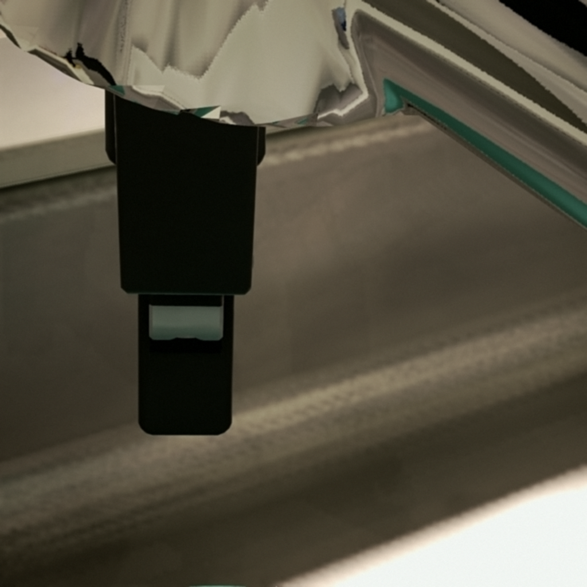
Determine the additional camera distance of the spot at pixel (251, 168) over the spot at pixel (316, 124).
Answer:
131 mm.
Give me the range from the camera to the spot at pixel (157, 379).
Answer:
It's about 339 mm away.
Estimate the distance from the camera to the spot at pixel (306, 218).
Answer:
The camera is 546 mm from the spot at pixel (306, 218).
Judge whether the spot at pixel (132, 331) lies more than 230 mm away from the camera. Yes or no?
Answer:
Yes
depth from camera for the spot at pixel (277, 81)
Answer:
It's about 149 mm away.
